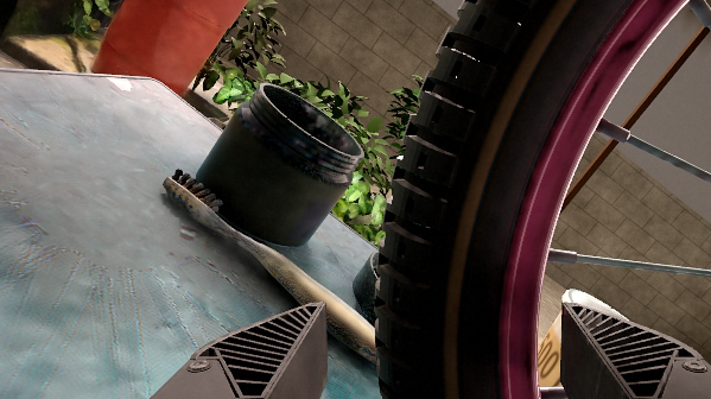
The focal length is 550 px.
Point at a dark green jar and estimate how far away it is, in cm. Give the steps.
Pixel: (273, 151)
Edges: (223, 131), (334, 206)
Apparent size = √((334 − 223)² + (206 − 131)²) = 134 px
Actual size ≈ 8.5 cm
Distance from the camera = focal length × actual size ÷ apparent size = 550 × 8.5 ÷ 134 = 34.9 cm
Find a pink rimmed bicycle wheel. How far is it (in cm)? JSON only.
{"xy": [503, 191], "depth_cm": 15.7}
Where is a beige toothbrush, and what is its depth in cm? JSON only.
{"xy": [359, 336], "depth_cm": 31.8}
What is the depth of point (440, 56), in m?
0.160
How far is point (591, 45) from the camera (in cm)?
15.4
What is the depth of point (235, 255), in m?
0.327
